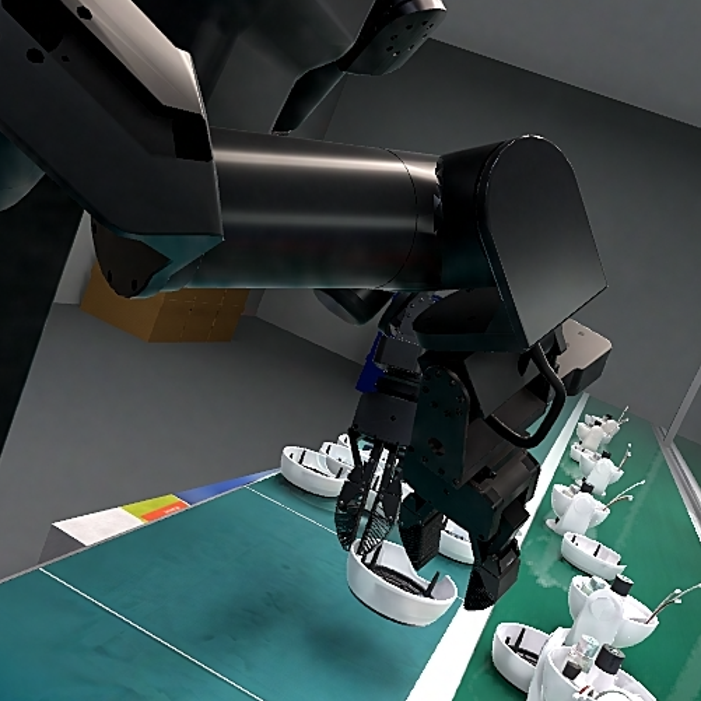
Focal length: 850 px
Question: Could you estimate how far the white cover located at (295, 469) is from the camera (cm)?
Answer: 130.9

Question: Along the viewing direction, how far away is the surface at (379, 358) (cm)?
Answer: 80.1

Question: How far into the scene is the surface at (86, 140), counting from the camera (cm)?
Answer: 29.9

Question: How far off is the surface at (221, 58) from the surface at (379, 358) (cm)?
Answer: 30.4

Question: Can you tell if the surface at (595, 290) is closer to the camera than the surface at (291, 112)? Return a boolean.
Answer: True

